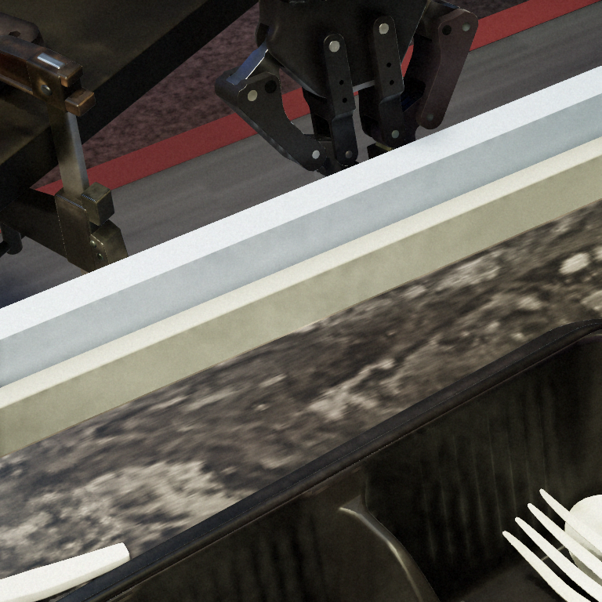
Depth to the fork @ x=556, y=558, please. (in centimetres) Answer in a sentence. Looking through the camera, the fork @ x=556, y=558 is about 66.8 cm away.
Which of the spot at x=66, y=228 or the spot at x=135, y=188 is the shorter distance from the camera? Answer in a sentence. Comparing the spot at x=66, y=228 with the spot at x=135, y=188, the nearer to the camera is the spot at x=66, y=228.
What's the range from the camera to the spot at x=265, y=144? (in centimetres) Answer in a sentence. Measured from the camera, the spot at x=265, y=144 is 232.8 cm away.
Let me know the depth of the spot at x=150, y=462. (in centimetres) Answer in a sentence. The camera depth at the spot at x=150, y=462 is 74.3 cm.
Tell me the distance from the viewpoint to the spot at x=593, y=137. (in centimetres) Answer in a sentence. The depth of the spot at x=593, y=137 is 98.2 cm.
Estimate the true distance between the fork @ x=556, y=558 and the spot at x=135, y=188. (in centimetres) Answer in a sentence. The estimated distance from the spot at x=135, y=188 to the fork @ x=556, y=558 is 165.5 cm.
